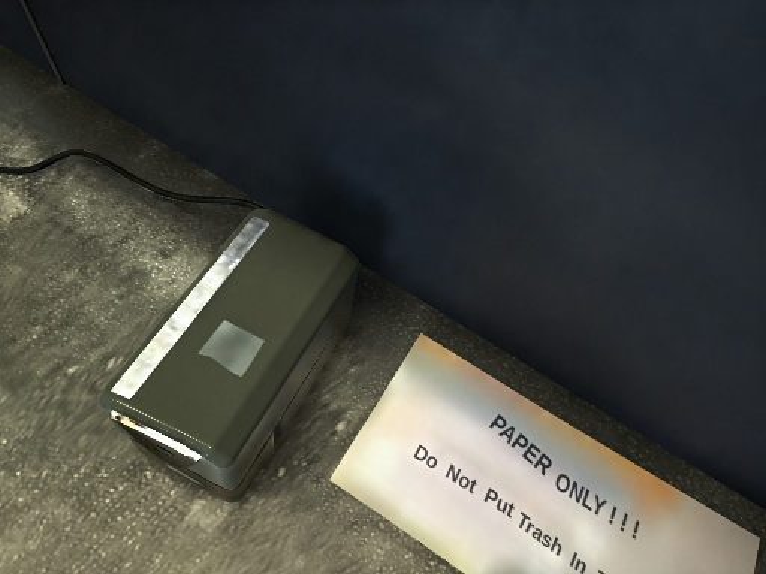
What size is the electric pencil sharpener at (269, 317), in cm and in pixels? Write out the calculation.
Actual size ≈ 15.7 cm
Endpoints: (156, 455), (334, 240)
Size in pixels = √((334 - 156)² + (455 - 240)²) = 279 px
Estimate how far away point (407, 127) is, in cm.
30.5
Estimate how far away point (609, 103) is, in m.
0.231
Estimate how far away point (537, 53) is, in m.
0.232
